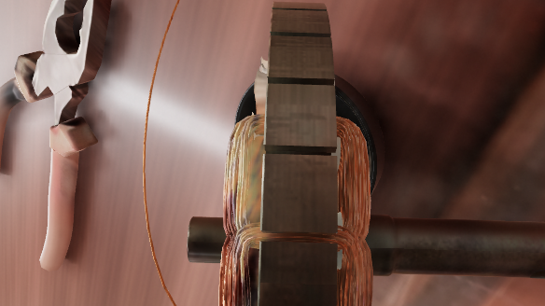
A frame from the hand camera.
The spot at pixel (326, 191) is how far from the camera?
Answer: ~8.7cm
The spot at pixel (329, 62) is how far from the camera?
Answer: ~9.9cm
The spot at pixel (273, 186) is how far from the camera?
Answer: ~8.7cm
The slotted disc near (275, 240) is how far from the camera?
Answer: ~9.7cm
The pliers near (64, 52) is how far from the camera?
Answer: ~26.1cm
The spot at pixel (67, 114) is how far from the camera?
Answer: ~28.6cm
